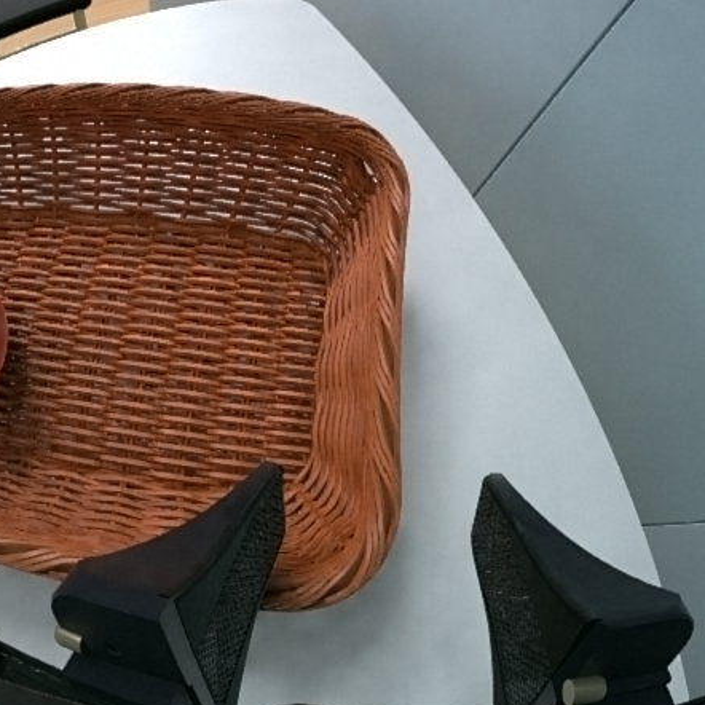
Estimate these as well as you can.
1. Please determine how far apart the basket at pixel 361,303 and the stool at pixel 35,5 are. Report lengths in inches. Reply in plain English.
I get 49.1 in.
2. i need the depth for the surface at 388,547
Report lengths in inches. Reply in plain English.
That's 5.0 in.
3. What distance separates the stool at pixel 35,5 from the camera in inches? Reply in plain English.
Roughly 25.3 in from the viewpoint.
4. which one closer to camera, the basket at pixel 361,303 or the surface at 248,587? Reply in plain English.
Looks like the surface at 248,587.
5. is the camera less than 1.4 in away from the surface at 212,584
True or false?
false
6. what is distance of the surface at 517,624 to the camera
Report lengths in inches. Reply in plain English.
2.9 in from the camera.
